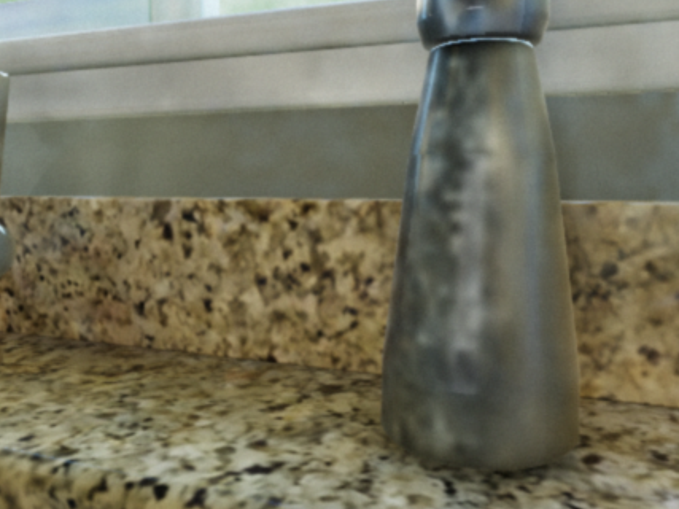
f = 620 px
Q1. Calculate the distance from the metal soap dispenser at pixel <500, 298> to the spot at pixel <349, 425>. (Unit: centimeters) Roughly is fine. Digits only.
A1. 10

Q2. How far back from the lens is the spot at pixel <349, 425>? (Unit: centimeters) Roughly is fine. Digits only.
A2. 28

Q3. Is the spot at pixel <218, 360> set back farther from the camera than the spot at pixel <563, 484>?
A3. Yes

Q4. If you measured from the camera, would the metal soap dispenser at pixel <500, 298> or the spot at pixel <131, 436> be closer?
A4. metal soap dispenser at pixel <500, 298>

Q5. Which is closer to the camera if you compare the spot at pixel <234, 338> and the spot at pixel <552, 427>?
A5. spot at pixel <552, 427>

